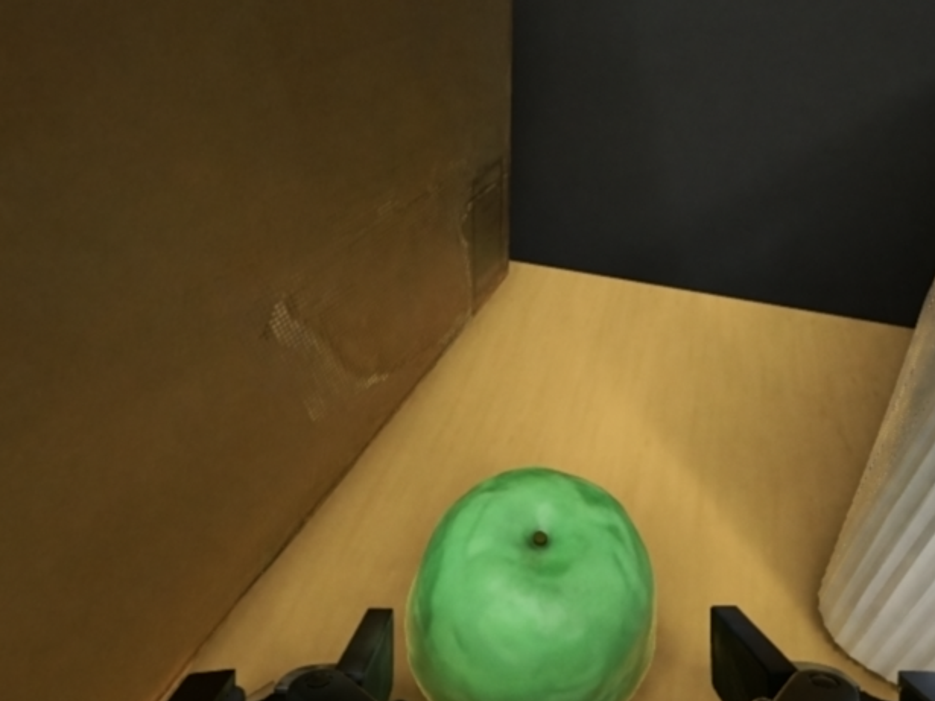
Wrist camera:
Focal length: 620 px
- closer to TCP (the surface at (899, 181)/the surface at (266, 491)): The surface at (266, 491)
